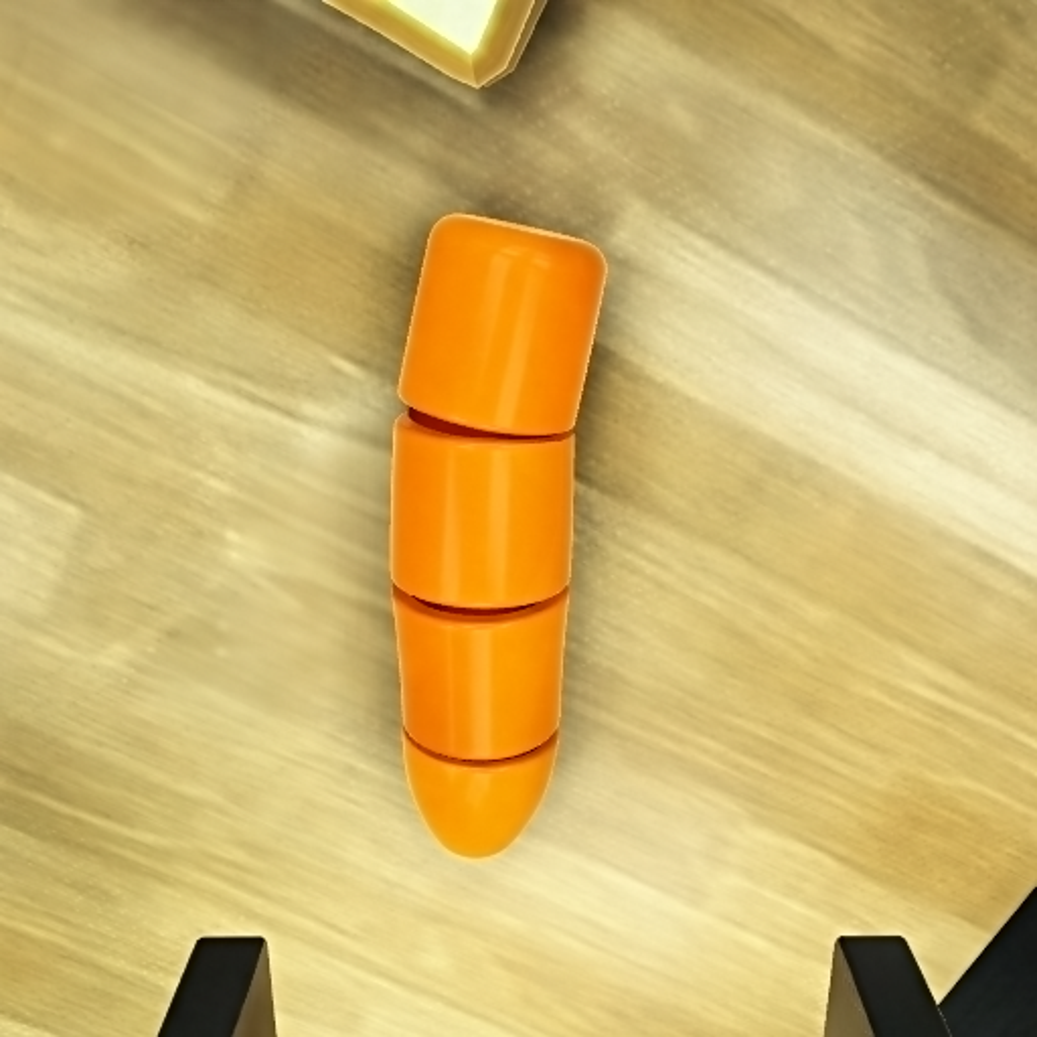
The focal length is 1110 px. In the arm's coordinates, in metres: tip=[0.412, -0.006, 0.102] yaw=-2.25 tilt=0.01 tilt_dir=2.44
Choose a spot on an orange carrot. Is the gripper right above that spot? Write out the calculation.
Orange carrot: at (470, 491)
Where the gripper would land: (537, 657)
Gap right in the image ~ -0.012 m
Gap up in the image ~ 0.035 m
Image right, in the arm's axes = (cos(yaw), sin(yaw)) = (cos(-2.25), sin(-2.25)) = (-0.628, -0.778)
Image up, in the arm's axes = (-sin(yaw), cos(yaw)) = (0.778, -0.628)
Move = gap right * image right + gap up * image up = -0.012 * (-0.628, -0.778) + 0.035 * (0.778, -0.628) = (0.035, -0.013) m
Goal = tip + move = (0.412, -0.006) + (0.035, -0.013) = (0.447, -0.019) m
Distance to move = sqrt(0.035**2 + (-0.013)**2) = 0.037 m
Lined up (within 0.02 m)? 0.037 >= 0.02, so no
